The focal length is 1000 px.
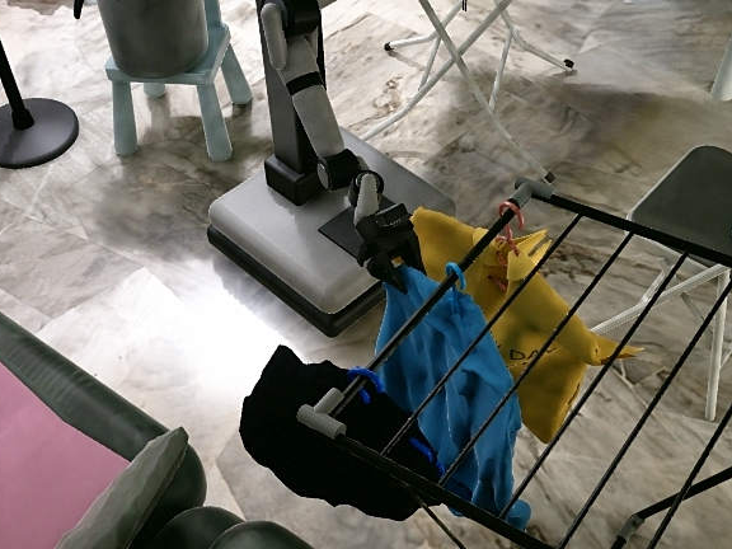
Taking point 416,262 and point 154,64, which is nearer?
point 416,262

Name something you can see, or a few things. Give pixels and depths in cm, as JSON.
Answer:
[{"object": "standing fan", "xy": [3, 136], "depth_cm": 296.7}, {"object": "black drying rack", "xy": [333, 428], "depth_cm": 130.9}, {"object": "folding table", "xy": [538, 52], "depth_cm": 309.8}]

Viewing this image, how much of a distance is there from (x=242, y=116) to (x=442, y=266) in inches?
56.28

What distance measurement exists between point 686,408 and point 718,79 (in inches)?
46.67

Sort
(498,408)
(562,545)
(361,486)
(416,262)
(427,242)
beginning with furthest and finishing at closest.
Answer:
(427,242), (416,262), (361,486), (498,408), (562,545)

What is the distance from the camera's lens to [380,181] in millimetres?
1719

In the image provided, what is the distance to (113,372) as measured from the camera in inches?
95.94

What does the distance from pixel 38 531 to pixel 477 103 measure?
1.928 metres

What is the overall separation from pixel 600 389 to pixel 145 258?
1.236 m

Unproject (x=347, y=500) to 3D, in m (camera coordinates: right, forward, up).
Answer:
(-0.030, 1.623, -0.368)

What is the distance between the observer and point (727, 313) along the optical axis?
8.217 ft

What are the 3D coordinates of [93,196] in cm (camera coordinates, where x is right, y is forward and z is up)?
(-77.2, 284.8, 22.2)

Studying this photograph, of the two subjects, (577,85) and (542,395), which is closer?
(542,395)

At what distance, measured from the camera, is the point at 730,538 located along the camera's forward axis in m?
2.101

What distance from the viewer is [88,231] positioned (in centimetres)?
275.5

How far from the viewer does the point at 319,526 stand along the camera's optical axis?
2.150 metres

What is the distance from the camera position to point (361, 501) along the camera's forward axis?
62.67 inches

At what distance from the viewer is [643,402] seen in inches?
91.93
